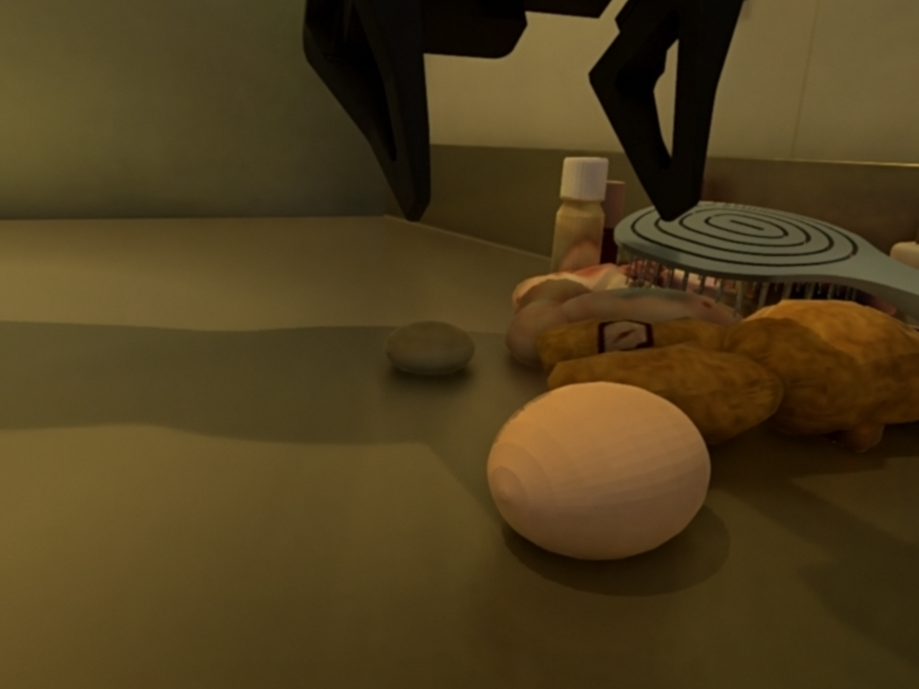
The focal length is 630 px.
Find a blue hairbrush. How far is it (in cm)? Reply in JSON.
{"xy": [710, 235], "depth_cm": 29.0}
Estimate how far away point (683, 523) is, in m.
0.143
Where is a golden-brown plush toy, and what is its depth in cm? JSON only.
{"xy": [768, 373], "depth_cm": 20.5}
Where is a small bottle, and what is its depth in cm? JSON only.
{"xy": [574, 214], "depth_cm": 38.7}
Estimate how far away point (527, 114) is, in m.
0.626
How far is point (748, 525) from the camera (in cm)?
16.3
